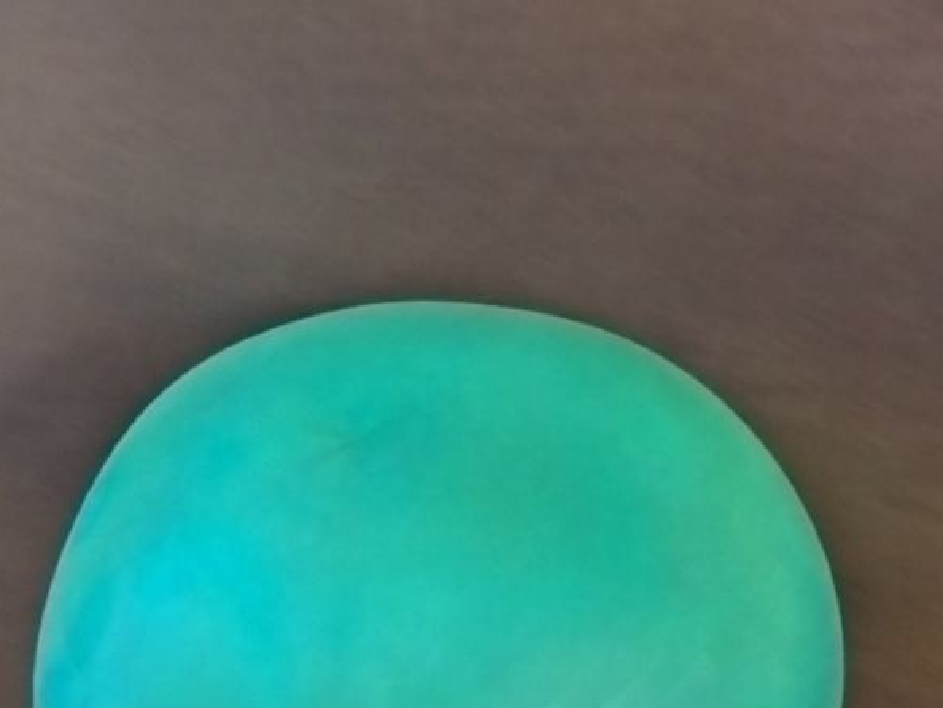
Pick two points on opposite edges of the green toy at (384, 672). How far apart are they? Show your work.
Real size ~ 3.8 cm
Endpoints: (34, 672), (844, 672)
Apparent size = 844 - 34 = 810 px
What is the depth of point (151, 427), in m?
0.085
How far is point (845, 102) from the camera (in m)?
0.102
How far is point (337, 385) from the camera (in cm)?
8.2
